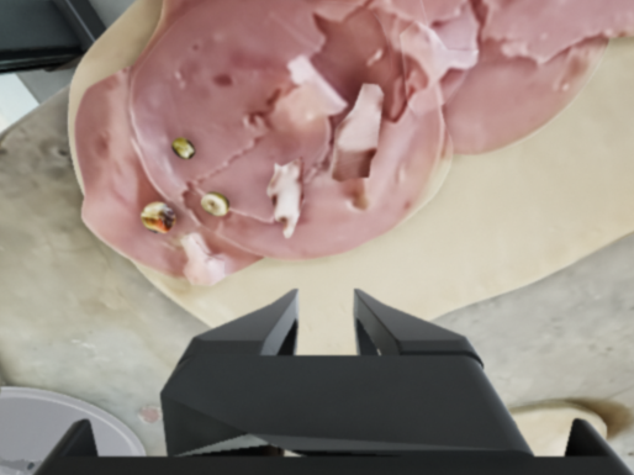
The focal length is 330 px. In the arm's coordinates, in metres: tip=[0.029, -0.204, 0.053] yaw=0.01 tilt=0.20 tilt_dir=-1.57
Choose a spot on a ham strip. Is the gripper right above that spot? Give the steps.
Ham strip: at (359, 151)
Where the gripper would land: (325, 246)
Offset right in the image ~ 0.016 m
Offset up in the image ~ 0.061 m
Image right, in the arm's axes = (cos(yaw), sin(yaw)) = (cos(0.01), sin(0.01)) = (1.000, 0.010)
Image up, in the arm's axes = (-sin(yaw), cos(yaw)) = (-0.010, 1.000)
Move = offset right * image right + offset up * image up = 0.016 * (1.000, 0.010) + 0.061 * (-0.010, 1.000) = (0.015, 0.061) m
Goal = tip + move = (0.029, -0.204) + (0.015, 0.061) = (0.044, -0.143) m
Length of the move = sqrt(0.015**2 + 0.061**2) = 0.063 m
Lined up (within 0.02 m)? 0.063 >= 0.02, so no
